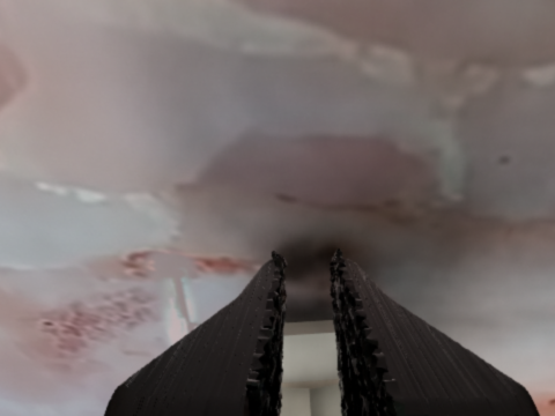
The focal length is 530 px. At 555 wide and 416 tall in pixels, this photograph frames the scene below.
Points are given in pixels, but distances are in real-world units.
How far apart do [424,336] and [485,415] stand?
2.3 centimetres

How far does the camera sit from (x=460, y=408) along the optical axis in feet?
0.232

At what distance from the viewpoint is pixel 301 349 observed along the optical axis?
0.583 ft

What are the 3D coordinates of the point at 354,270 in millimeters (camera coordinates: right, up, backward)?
(19, -16, -130)

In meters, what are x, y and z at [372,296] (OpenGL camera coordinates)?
(0.021, -0.019, -0.113)

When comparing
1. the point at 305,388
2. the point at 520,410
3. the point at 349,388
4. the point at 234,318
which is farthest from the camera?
the point at 305,388

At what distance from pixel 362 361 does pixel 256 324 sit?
0.021 metres

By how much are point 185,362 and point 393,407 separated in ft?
0.108

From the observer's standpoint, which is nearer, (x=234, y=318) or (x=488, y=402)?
(x=488, y=402)

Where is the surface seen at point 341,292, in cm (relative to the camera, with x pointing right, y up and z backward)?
(1.6, -2.1, -12.9)

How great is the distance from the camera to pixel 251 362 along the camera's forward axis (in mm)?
84

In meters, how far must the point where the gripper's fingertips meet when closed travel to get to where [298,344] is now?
0.037

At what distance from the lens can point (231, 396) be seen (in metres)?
0.074

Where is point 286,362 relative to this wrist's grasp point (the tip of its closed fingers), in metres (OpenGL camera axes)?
(-0.006, -0.035, -0.033)

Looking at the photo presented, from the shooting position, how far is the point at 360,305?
0.106 meters

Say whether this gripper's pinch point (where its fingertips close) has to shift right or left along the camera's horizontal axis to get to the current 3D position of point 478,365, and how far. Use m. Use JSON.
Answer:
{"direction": "right", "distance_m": 0.022}

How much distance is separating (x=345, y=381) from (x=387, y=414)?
2.07 inches

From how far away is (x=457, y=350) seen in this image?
0.284ft

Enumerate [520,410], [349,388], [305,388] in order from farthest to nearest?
[305,388]
[349,388]
[520,410]

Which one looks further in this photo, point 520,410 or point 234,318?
point 234,318

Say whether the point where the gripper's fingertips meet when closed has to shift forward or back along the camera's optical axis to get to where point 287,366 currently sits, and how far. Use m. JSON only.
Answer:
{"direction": "forward", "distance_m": 0.036}

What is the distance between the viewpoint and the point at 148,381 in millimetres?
78

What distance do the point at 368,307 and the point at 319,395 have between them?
3.96 inches

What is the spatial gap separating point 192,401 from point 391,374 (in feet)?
0.096

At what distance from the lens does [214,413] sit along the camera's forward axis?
0.071 m

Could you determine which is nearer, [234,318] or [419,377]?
[419,377]

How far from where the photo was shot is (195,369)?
82 mm
